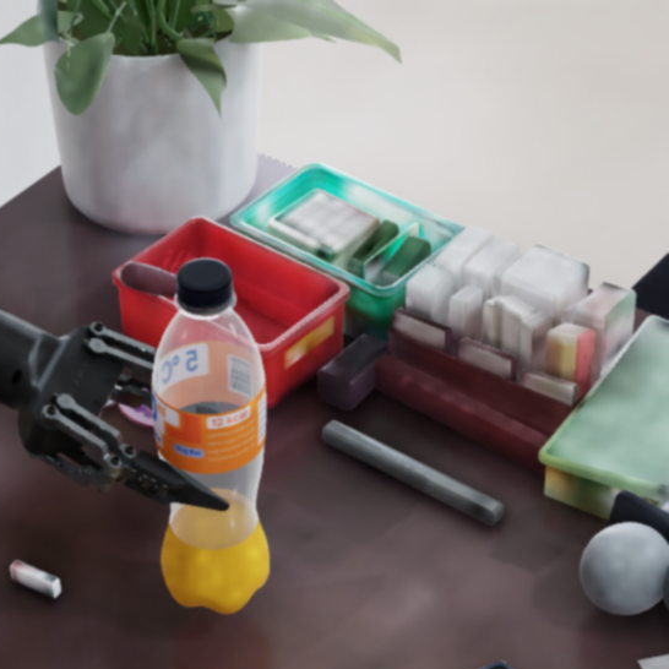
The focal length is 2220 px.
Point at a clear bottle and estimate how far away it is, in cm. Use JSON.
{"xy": [208, 373], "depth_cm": 121.4}
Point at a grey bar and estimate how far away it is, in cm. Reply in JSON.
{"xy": [386, 462], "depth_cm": 145.7}
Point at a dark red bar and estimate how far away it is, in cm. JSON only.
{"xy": [415, 364], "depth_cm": 151.8}
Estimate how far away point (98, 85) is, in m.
1.457
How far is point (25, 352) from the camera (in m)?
1.268
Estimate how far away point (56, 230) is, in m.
1.688
